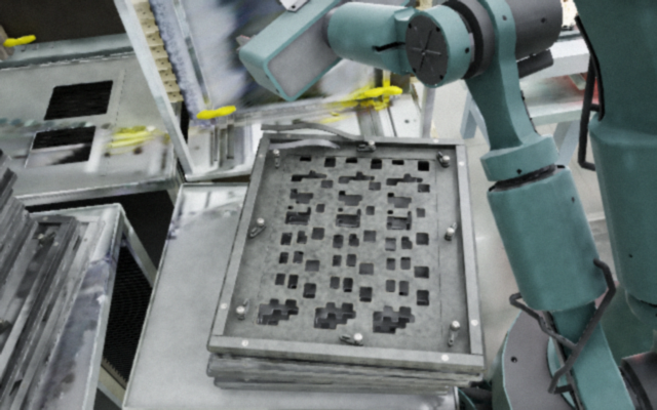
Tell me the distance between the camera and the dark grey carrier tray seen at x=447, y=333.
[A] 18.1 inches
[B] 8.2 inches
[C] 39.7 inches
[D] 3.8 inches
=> [A] 18.1 inches
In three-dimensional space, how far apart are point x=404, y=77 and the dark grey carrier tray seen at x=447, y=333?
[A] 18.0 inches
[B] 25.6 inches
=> [A] 18.0 inches
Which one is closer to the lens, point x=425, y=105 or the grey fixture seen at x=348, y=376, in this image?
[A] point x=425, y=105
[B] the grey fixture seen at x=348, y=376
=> [B] the grey fixture seen at x=348, y=376
